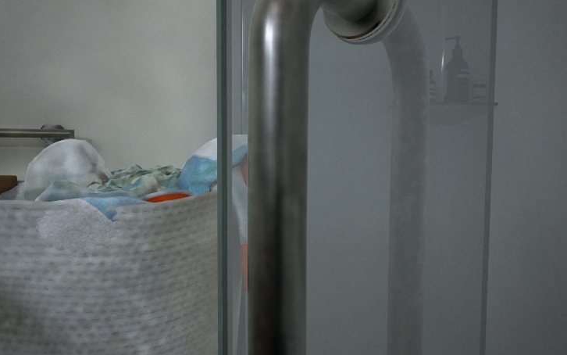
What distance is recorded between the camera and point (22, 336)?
430 millimetres

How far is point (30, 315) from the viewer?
0.425 meters

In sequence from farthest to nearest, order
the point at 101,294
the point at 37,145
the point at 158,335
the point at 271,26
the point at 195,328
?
1. the point at 37,145
2. the point at 195,328
3. the point at 158,335
4. the point at 101,294
5. the point at 271,26

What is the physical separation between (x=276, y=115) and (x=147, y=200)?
40.0 cm

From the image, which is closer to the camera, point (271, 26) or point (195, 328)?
point (271, 26)

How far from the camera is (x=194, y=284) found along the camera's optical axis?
490 mm

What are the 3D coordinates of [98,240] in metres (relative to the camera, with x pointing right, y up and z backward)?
(-0.188, -0.064, -0.415)

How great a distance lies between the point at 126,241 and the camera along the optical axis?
0.428m

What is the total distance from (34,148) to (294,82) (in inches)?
37.40

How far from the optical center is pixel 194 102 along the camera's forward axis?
3.400 feet

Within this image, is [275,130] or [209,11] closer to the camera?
[275,130]

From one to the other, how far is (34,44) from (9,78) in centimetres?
8.9

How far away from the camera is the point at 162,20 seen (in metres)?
0.989

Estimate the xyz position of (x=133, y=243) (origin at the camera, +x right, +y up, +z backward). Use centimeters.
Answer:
(-15.9, -7.0, -43.2)

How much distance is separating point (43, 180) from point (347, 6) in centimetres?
60.8

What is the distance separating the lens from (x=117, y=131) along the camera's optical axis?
96.2 centimetres

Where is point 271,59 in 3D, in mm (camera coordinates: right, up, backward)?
(-3, 33, -114)

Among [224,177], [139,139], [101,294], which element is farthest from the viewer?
[139,139]

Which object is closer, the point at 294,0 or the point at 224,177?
the point at 294,0

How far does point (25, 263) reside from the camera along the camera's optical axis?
1.332 feet

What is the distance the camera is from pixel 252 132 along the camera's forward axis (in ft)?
0.389

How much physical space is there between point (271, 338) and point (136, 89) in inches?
37.73

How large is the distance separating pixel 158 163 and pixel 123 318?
616 mm
